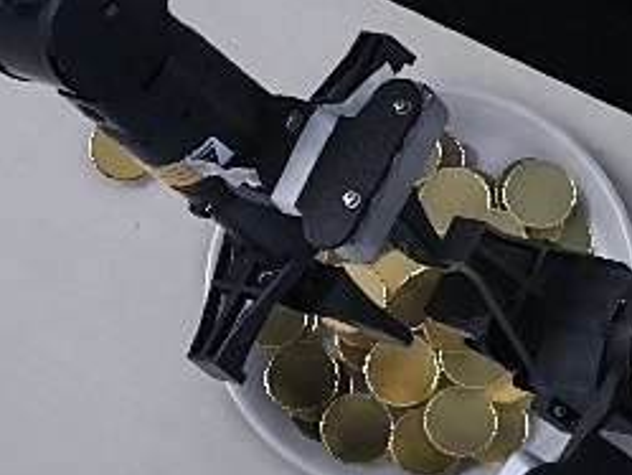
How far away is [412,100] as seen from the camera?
6.213 ft

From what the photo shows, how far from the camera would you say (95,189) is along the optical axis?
2155 mm

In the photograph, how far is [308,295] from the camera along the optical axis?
1.963m

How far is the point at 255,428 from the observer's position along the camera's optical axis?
6.891ft

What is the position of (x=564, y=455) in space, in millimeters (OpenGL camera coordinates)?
(101, -88, -1873)

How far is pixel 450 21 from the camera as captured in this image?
96.20 inches

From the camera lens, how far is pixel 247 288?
1.954m

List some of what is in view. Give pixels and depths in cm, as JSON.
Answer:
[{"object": "light grey plate", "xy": [493, 143], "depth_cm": 215.2}, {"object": "gold coin", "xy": [295, 379], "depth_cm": 211.4}]

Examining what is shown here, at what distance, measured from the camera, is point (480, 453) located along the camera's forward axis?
210.7 centimetres

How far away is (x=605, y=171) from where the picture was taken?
214.9cm
